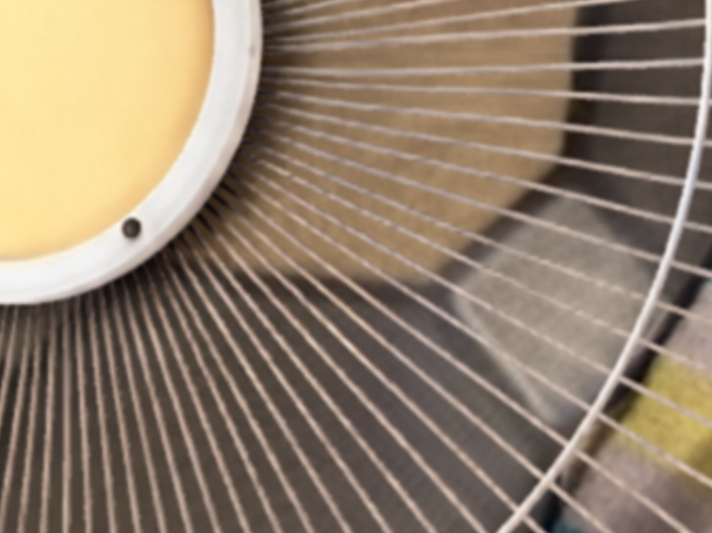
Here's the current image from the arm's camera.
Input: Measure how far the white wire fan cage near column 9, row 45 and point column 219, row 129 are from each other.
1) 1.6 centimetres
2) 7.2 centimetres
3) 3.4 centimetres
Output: 2)
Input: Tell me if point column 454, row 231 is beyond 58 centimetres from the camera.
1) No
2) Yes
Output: 1)
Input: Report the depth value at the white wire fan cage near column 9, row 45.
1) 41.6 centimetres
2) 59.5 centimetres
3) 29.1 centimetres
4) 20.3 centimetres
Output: 1)
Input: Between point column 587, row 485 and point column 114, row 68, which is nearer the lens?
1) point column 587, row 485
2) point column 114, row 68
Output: 1)
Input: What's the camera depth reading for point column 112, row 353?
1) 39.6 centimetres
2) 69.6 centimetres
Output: 1)
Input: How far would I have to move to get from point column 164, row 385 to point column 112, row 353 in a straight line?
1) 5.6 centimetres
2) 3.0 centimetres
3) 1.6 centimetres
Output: 3)
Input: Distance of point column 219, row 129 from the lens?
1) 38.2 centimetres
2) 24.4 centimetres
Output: 1)
